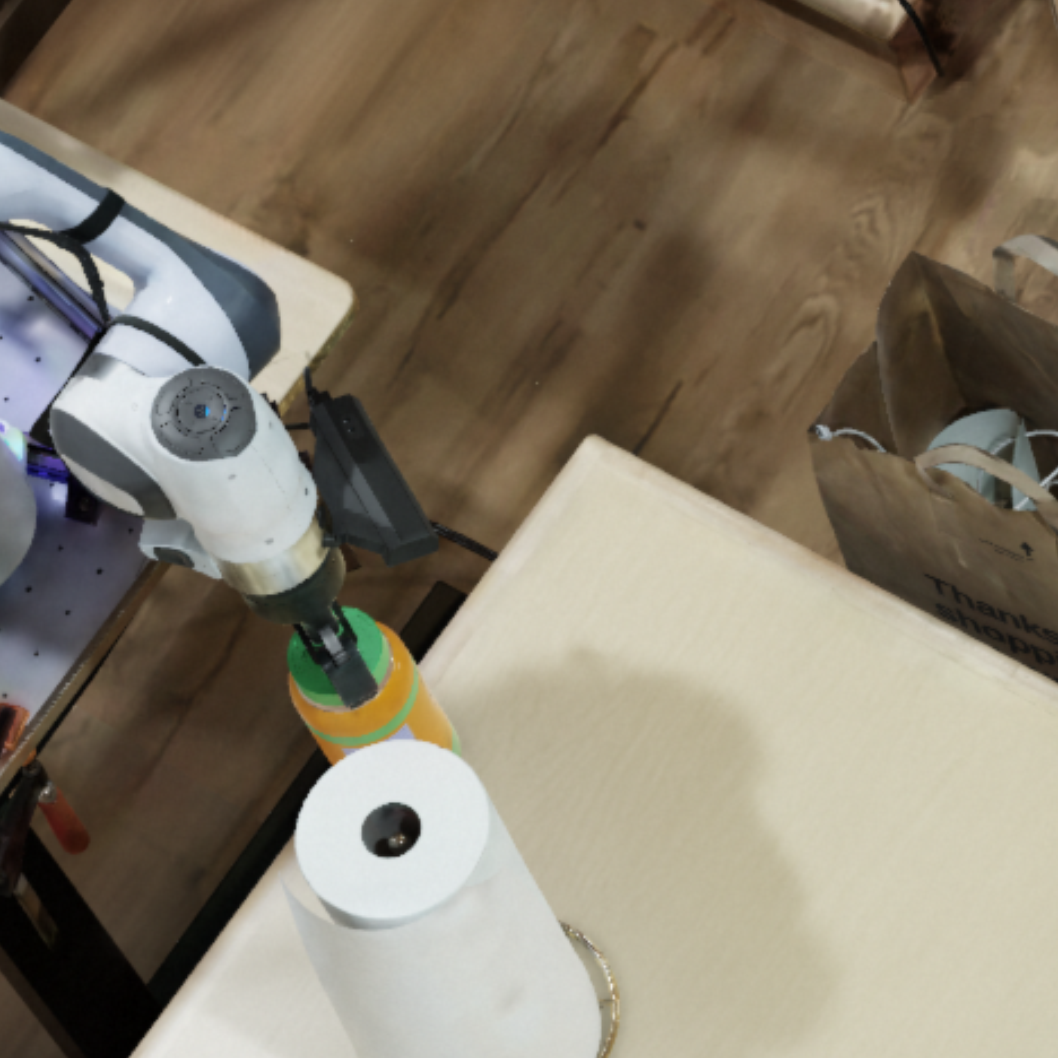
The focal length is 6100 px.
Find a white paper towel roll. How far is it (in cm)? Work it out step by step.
Position in the image: (428, 839)
Edge pixels: (326, 994), (540, 891)
Size in pixels = √((540 - 326)² + (994 - 891)²) = 237 px
Physical size ≈ 16.4 cm
Distance from the camera = focal length · physical size / size in pixels = 6100 · 16.4 / 237 = 422.1 cm
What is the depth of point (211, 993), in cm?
442.2
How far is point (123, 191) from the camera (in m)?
4.81
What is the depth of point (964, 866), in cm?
432.7
